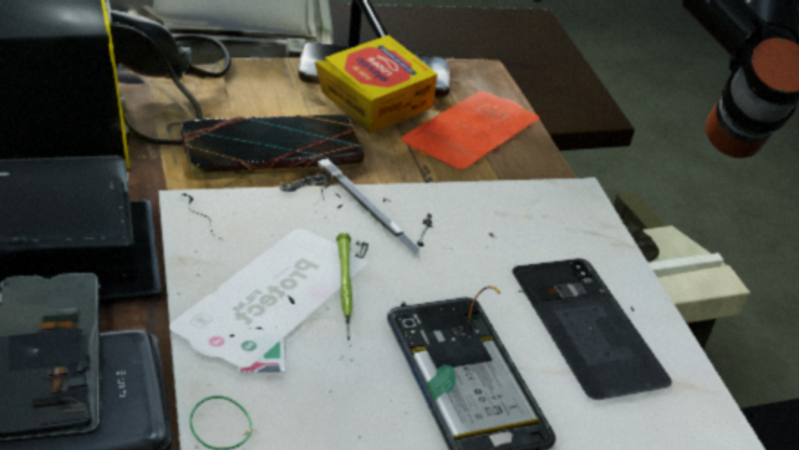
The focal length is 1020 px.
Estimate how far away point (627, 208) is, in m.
1.88
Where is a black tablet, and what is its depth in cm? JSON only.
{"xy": [74, 216], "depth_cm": 80.1}
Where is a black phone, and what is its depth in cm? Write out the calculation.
Position in the image: (214, 137)
Edge pixels: (184, 147), (359, 142)
Span in pixels = √((359 - 184)² + (147 - 142)²) = 175 px
Physical span ≈ 16.2 cm
Distance = focal length · physical span / span in pixels = 1020 · 16.2 / 175 = 94.4 cm
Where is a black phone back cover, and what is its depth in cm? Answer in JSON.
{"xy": [580, 291], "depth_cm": 85.2}
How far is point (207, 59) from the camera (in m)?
1.29
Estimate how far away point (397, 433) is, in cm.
70.4
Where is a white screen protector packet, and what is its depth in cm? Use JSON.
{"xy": [255, 291], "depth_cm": 79.0}
